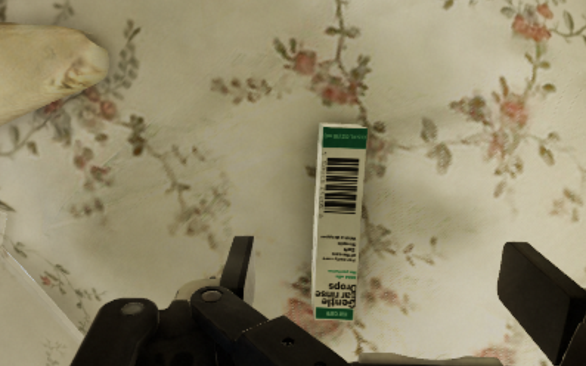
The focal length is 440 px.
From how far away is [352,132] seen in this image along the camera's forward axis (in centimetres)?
21.5

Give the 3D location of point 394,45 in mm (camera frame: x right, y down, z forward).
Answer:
(55, -75, 240)

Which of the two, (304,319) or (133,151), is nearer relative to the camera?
(133,151)

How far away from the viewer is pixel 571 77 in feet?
0.826

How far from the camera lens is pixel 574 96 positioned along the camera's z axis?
0.825ft

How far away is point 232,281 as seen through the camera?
0.121 m

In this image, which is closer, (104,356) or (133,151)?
(104,356)

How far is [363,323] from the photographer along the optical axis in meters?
0.273

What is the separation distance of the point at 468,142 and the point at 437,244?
0.061 metres

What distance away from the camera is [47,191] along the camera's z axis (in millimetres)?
258

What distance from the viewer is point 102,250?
10.41 inches

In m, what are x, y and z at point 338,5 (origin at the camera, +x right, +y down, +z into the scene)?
(0.024, -0.096, 0.237)

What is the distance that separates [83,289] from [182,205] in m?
0.094

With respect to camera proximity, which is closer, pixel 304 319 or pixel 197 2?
pixel 197 2

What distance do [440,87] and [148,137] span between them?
166mm

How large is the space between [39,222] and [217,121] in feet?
0.443

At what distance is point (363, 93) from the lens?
245mm
